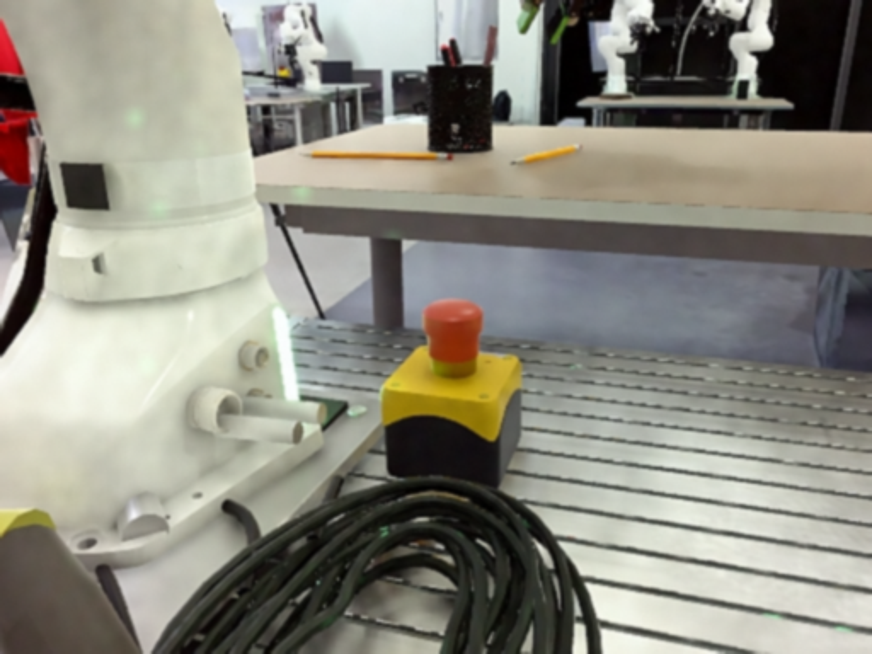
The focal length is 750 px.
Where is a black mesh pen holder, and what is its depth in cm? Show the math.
Location: (436, 106)
Opposite edges: (459, 66), (459, 152)
Size in pixels = 152 - 66 = 86 px
True size ≈ 9.8 cm
Depth = focal length * true size / size in pixels = 750 * 9.8 / 86 = 85.5 cm
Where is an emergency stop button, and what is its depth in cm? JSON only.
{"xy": [479, 404], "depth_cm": 43.7}
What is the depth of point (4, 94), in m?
0.390
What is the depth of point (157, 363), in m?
0.384
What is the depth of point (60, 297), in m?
0.407
